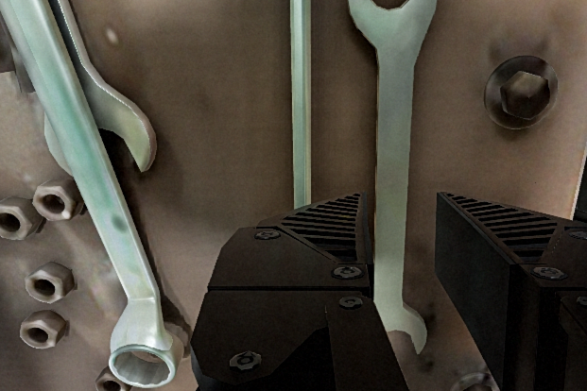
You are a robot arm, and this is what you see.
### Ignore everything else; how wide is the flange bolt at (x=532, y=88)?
~17 millimetres.

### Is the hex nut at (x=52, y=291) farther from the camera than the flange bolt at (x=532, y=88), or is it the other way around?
The hex nut.

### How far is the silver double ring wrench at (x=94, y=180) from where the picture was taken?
~145 millimetres.

